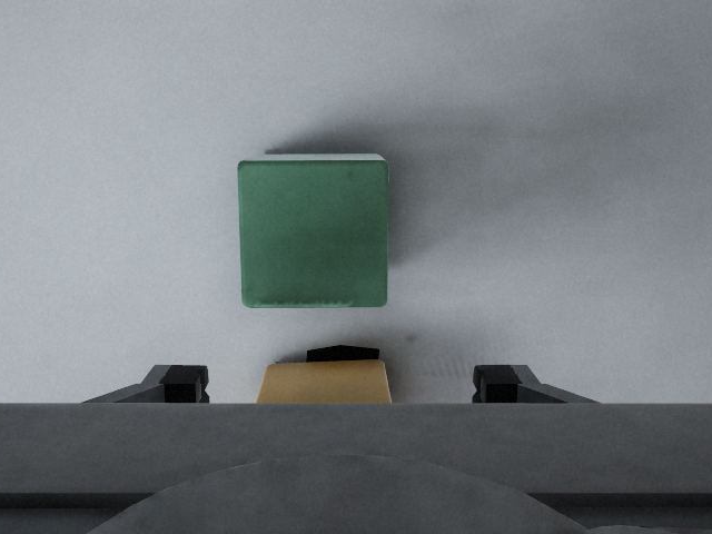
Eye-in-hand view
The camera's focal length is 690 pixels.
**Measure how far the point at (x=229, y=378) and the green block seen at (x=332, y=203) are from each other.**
100 mm

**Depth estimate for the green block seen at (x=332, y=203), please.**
216 mm

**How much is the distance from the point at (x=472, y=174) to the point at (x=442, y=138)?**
18 mm

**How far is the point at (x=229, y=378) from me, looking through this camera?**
278 mm

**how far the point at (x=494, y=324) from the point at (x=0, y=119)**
203 mm

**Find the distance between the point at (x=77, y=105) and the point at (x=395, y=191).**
123 mm

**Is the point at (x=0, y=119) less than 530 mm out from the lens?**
yes

